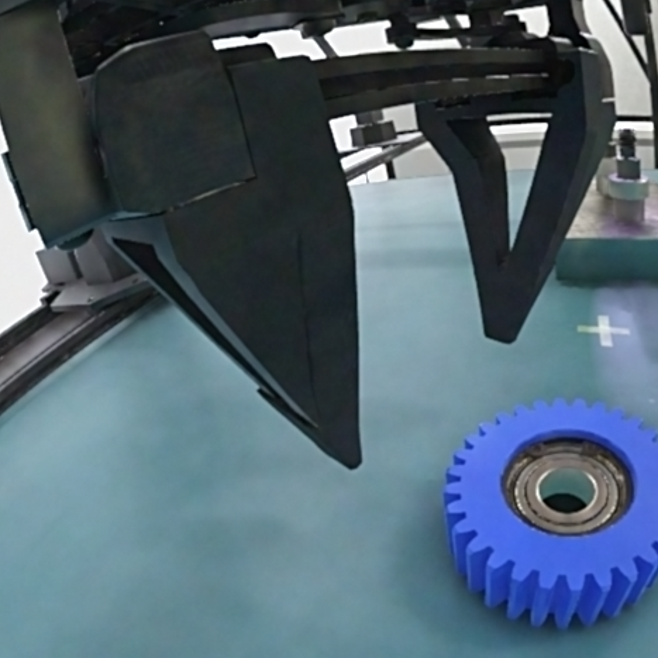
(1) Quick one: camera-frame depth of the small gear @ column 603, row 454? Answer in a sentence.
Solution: The estimated depth of the small gear @ column 603, row 454 from the camera is 3.9 inches.
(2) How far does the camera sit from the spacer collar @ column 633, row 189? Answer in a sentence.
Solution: From the viewpoint of this photo, the spacer collar @ column 633, row 189 is 7.8 inches away.
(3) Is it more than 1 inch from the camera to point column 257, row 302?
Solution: yes
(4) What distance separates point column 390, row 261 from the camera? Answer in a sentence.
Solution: From the lens, point column 390, row 261 is about 12.1 inches away.
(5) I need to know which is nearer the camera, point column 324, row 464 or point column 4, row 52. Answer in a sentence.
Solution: Of the two, point column 324, row 464 and point column 4, row 52, the one nearest the camera is point column 4, row 52.
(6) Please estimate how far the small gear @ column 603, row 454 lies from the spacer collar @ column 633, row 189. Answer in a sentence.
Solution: The small gear @ column 603, row 454 and the spacer collar @ column 633, row 189 sit about 6.9 inches from each other.
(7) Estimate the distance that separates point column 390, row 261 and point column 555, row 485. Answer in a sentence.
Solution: Taking depth into account, point column 390, row 261 and point column 555, row 485 are 8.8 inches apart.
